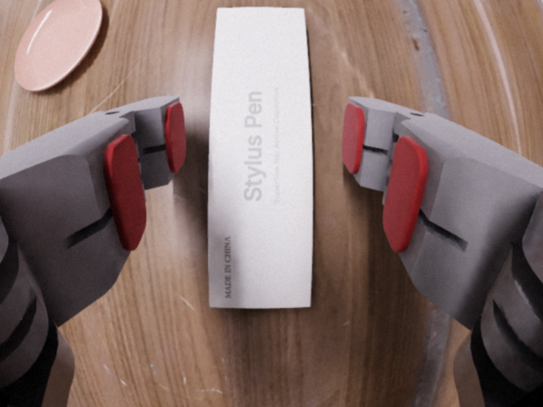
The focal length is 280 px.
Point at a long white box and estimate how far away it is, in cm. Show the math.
Location: (269, 232)
Endpoints: (208, 157), (312, 157)
Span in pixels = 312 - 208 = 104 px
Real span: about 5.9 cm
Depth = focal length * real span / span in pixels = 280 * 5.9 / 104 = 15.9 cm
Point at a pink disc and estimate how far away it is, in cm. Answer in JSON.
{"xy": [58, 47], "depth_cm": 18.0}
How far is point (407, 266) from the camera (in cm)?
6.5
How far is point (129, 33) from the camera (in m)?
0.182
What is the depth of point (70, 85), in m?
0.179
